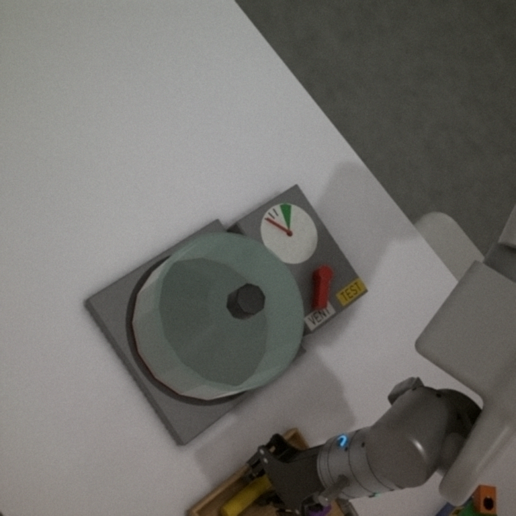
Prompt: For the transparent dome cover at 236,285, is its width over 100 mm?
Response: yes

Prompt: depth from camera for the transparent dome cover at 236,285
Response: Looks like 831 mm.

